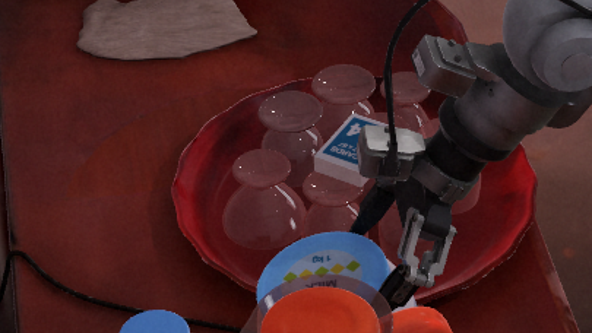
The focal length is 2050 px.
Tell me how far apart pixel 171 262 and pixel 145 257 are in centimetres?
2.8

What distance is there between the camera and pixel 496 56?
64.25 inches

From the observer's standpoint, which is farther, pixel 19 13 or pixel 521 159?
pixel 19 13

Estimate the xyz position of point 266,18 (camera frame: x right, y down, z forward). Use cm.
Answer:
(-3.4, -17.1, 235.7)

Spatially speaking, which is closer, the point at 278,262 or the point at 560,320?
the point at 278,262

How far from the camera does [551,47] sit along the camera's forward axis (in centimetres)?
156.5

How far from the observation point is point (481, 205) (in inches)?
82.06

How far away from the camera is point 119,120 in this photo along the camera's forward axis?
87.52 inches

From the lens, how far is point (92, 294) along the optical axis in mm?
2014

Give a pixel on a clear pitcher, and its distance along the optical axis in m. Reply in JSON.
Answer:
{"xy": [404, 329], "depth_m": 1.515}

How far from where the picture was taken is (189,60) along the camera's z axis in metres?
2.301

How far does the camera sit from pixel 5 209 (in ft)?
9.650

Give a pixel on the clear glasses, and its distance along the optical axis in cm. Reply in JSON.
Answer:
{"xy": [255, 213], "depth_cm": 203.5}

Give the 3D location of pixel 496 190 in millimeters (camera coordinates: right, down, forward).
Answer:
(205, 25, 2097)

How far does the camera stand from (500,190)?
6.866ft

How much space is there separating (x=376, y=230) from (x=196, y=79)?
328 mm

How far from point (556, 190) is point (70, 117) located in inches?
44.62

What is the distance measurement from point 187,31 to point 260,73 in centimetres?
11.2

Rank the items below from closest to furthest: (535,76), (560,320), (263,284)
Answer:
1. (535,76)
2. (263,284)
3. (560,320)
